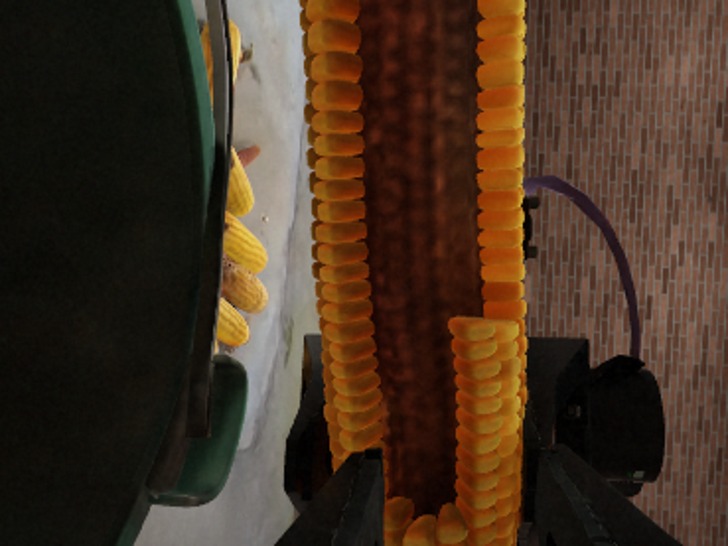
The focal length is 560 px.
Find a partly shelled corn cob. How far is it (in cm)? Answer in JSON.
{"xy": [427, 36], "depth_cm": 11.0}
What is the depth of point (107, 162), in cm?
23.0
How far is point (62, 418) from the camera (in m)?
0.213
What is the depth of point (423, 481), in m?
0.121
